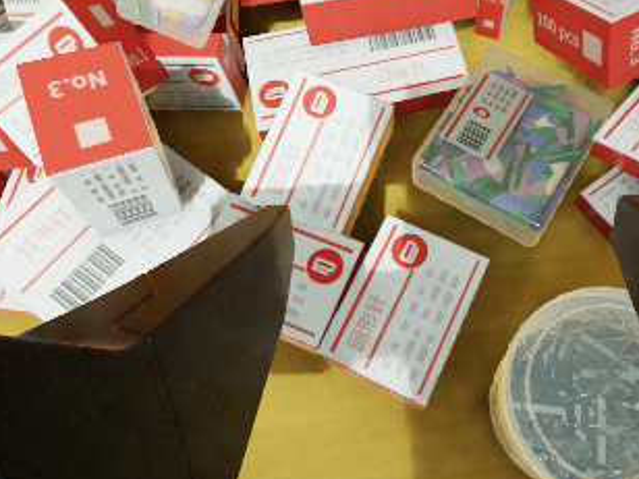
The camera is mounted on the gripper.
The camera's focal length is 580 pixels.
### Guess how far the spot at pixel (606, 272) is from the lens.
20.7 cm

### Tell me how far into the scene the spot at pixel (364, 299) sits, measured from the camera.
18.8 cm

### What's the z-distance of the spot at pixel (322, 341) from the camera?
18.6 cm

